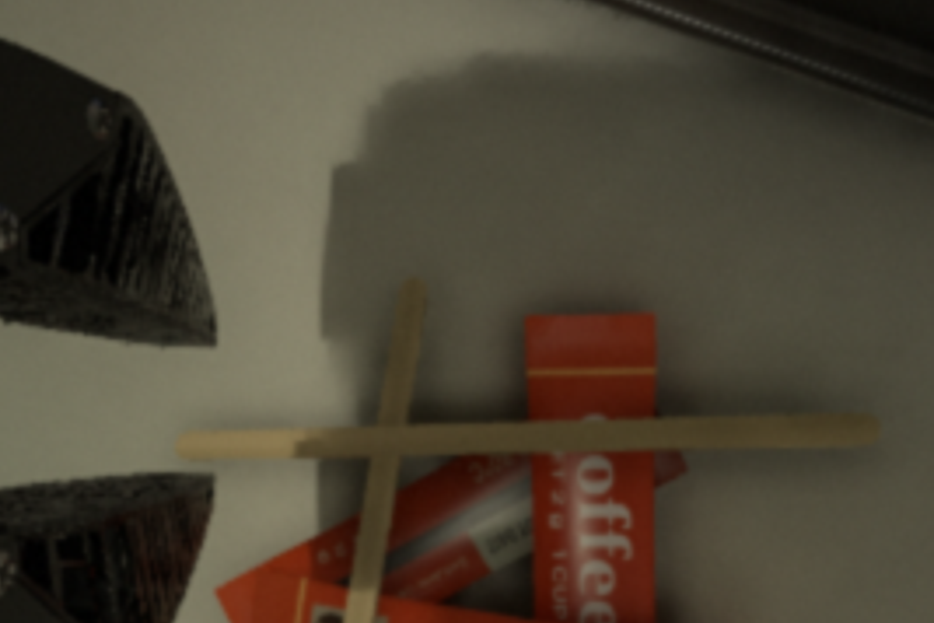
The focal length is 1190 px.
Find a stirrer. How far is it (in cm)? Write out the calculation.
Pixel: (501, 435)
Edge pixels: (175, 444), (881, 429)
Span in the image = √((881 − 175)² + (444 − 429)²) = 706 px
Actual span ≈ 13.9 cm
Distance from the camera = focal length × actual span / span in the image = 1190 × 13.9 / 706 = 23.4 cm
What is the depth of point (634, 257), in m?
0.233
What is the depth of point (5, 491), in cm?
16.2
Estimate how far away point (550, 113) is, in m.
0.235
